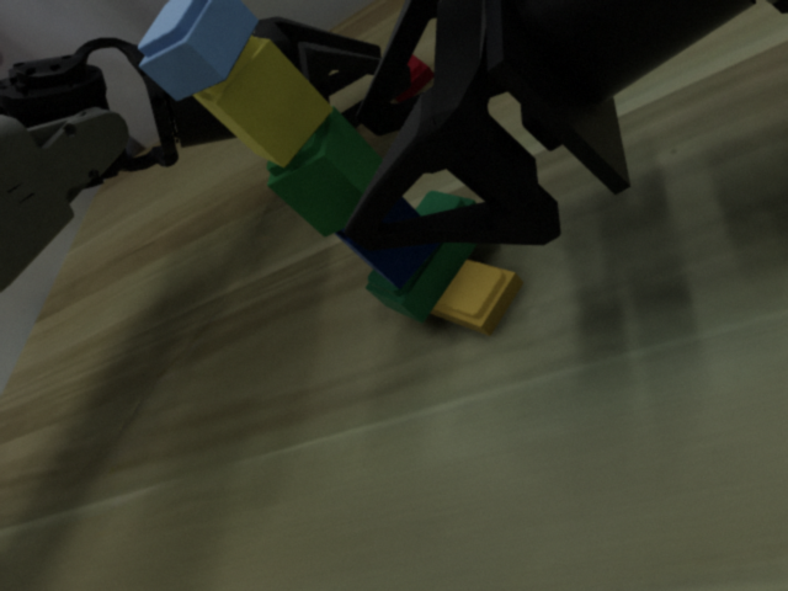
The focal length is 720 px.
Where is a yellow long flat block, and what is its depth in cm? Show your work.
Position in the image: (486, 303)
Opposite edges: (460, 325), (496, 267)
Span in the image = √((496 - 460)² + (325 - 267)²) = 68 px
Actual span ≈ 3.4 cm
Distance from the camera = focal length · actual span / span in the image = 720 · 3.4 / 68 = 36.0 cm
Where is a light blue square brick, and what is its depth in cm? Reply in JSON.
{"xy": [184, 57], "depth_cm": 25.4}
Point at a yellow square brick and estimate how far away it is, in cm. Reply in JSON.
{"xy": [283, 101], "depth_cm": 28.0}
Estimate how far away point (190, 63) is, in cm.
25.6
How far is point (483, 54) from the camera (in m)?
0.223
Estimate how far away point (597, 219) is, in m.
0.344
